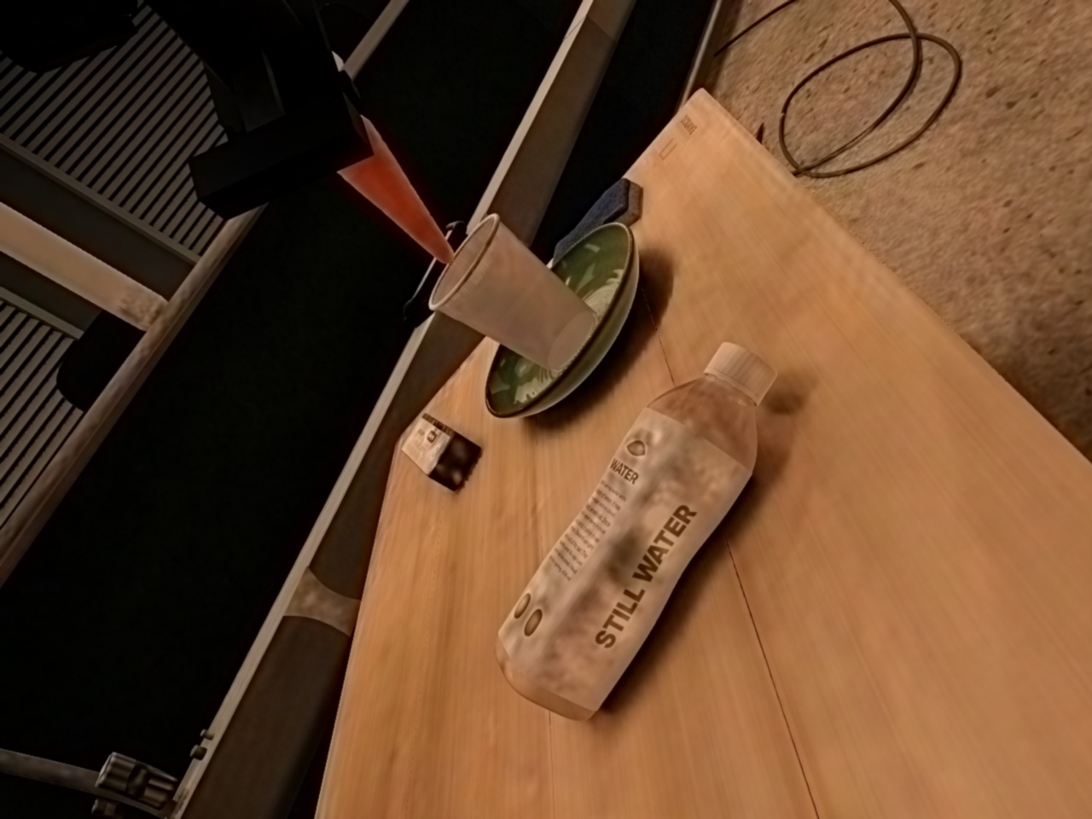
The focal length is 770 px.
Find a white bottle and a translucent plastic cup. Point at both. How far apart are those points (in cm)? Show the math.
White bottle: at (669, 447), depth ≈ 38.3 cm
Translucent plastic cup: at (485, 293), depth ≈ 60.8 cm
Offset in the image plane ≈ 15.6 cm
Depth offset = 60.8 − 38.3 = 22.5 cm
Total distance = √(offset in the image plane² + depth offset²) = √(15.6² + 22.5²) = 27.4 cm
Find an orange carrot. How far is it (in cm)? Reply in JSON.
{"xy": [402, 198], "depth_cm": 57.1}
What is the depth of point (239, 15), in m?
0.387
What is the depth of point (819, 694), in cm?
30.3
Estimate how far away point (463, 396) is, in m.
0.907
